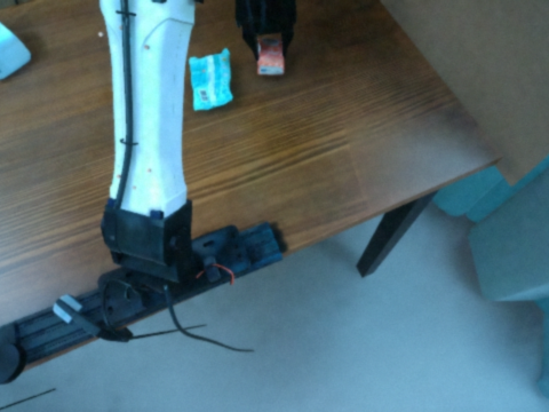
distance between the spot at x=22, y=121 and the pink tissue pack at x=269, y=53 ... 19.0 inches
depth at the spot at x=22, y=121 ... 26.2 inches
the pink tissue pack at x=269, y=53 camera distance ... 25.4 inches
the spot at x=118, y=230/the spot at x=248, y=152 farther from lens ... The spot at x=248, y=152
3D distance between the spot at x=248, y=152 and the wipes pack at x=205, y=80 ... 6.7 inches
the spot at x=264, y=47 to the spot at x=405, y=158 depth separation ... 3.4 inches
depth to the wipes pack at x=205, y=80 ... 25.3 inches
